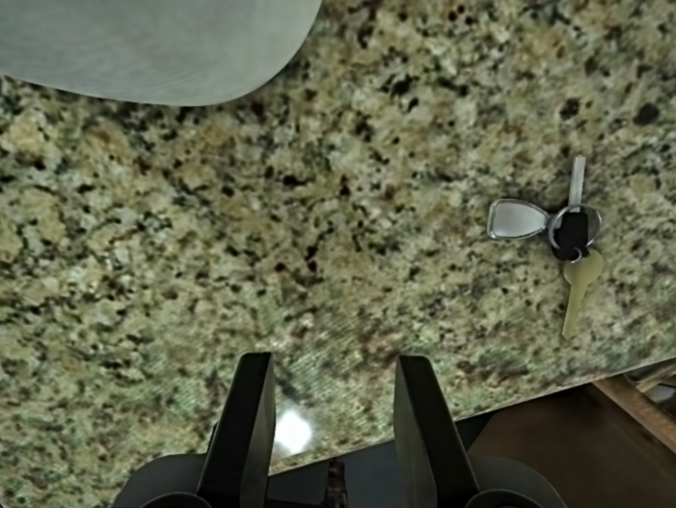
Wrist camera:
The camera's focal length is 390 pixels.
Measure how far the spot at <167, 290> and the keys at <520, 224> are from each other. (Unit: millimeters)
197 mm
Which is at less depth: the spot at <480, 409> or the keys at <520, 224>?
the keys at <520, 224>
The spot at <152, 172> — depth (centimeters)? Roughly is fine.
20 cm
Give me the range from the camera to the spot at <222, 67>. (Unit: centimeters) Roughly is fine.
12 cm
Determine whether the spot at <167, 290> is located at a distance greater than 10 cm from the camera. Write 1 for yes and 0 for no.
1
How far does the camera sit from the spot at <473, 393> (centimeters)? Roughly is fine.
25 cm
